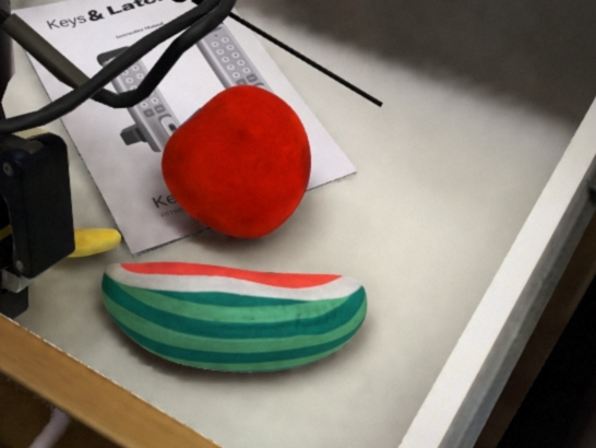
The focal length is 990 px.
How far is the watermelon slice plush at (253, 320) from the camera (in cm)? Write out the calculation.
Real size ≈ 12.7 cm
Edge pixels: (106, 308), (359, 329)
Apparent size = sqrt((359 - 106)^2 + (329 - 308)^2) = 254 px
Distance = focal length * real size / apparent size = 990 * 12.7 / 254 = 49.5 cm
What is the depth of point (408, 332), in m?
0.519
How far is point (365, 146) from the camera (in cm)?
59.8
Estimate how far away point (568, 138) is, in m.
0.606
